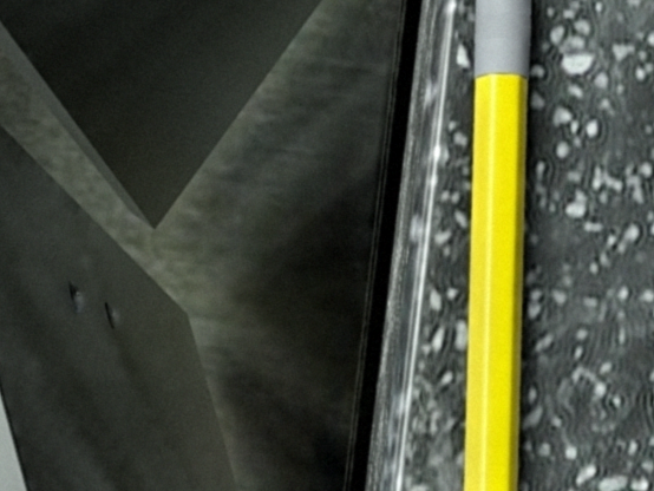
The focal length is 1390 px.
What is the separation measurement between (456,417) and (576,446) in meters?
0.02

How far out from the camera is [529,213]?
0.661 ft

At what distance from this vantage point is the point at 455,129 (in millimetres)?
202

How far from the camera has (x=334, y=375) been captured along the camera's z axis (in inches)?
41.65

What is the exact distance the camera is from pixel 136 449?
1.346 ft

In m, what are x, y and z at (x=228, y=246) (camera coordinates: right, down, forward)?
(-0.076, 0.001, 1.066)

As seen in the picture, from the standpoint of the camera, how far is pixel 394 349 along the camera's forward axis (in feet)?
0.67

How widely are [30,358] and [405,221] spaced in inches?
3.71

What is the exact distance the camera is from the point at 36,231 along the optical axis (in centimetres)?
33.3

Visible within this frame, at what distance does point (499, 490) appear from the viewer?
0.19m

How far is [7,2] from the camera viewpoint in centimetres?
42.8

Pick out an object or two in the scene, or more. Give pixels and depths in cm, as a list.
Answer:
- yellow pencil [507, 18]: 19.7 cm

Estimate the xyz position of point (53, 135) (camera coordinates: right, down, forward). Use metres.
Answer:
(-0.211, -0.085, 1.072)
